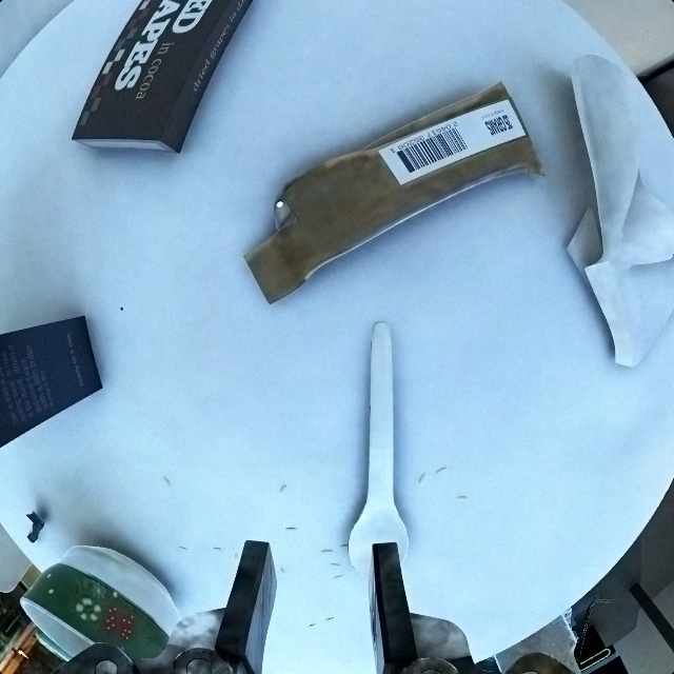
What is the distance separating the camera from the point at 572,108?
116mm

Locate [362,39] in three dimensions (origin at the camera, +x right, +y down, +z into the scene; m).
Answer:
(0.013, -0.146, 0.114)

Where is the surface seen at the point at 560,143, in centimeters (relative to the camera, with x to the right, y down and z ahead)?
(11.6, -10.0, 12.1)

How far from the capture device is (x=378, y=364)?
5.56 inches

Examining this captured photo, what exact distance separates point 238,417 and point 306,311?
0.205ft

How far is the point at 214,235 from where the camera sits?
0.135 meters

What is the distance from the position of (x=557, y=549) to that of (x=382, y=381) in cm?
20.8

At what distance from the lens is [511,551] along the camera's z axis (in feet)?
0.559

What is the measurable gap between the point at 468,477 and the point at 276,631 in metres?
0.214

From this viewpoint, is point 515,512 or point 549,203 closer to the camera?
point 549,203

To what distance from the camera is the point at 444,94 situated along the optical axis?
11.9 centimetres

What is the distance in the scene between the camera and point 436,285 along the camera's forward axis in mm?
138

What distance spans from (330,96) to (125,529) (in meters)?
0.295

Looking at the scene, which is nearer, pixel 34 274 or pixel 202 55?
pixel 202 55

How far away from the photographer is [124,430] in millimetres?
156

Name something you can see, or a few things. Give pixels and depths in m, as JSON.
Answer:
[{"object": "brown wrapped bar", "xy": [345, 216], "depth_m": 0.116}, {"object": "white crumpled napkin", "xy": [612, 97], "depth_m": 0.078}, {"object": "white spoon", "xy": [383, 513], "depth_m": 0.158}, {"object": "dark snack box", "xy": [154, 96], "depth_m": 0.102}]

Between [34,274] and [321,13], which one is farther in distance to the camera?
[34,274]

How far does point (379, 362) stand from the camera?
0.141 metres
